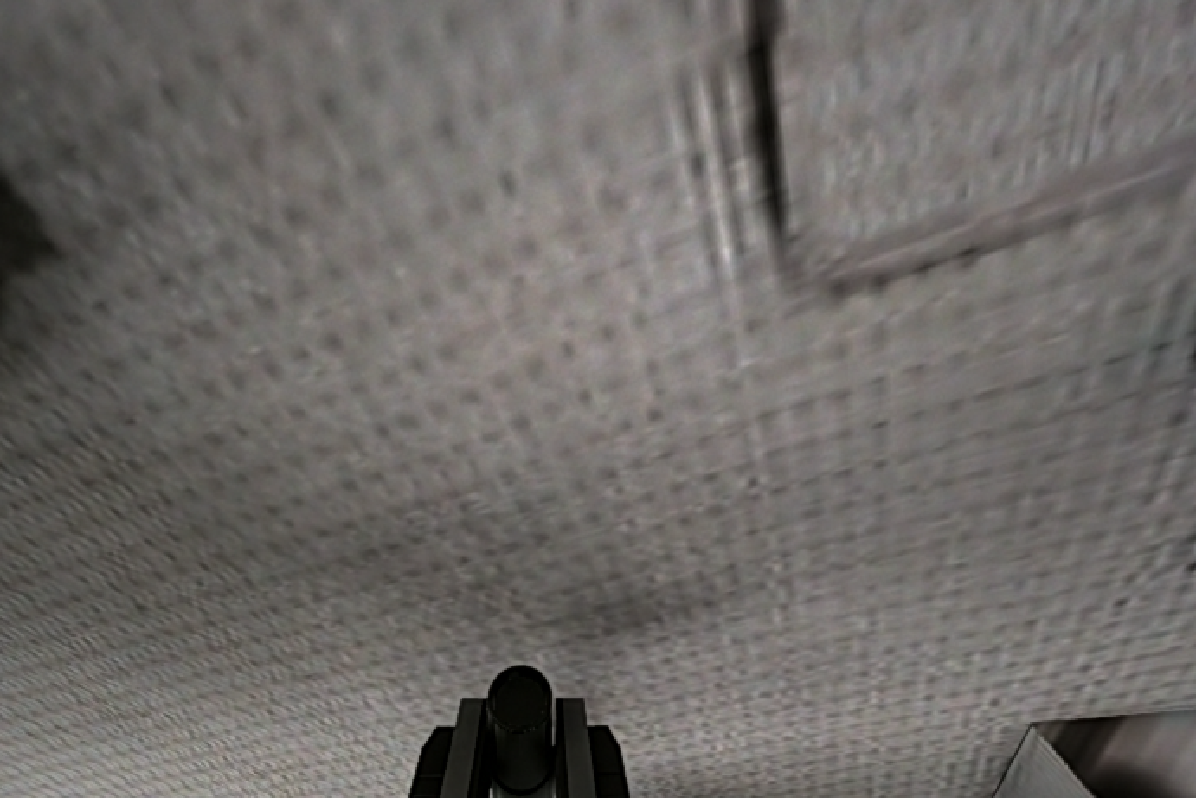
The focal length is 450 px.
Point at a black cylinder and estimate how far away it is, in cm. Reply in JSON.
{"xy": [521, 738], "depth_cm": 8.9}
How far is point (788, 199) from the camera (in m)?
0.081
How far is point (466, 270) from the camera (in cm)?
8.8
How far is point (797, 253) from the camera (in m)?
0.086
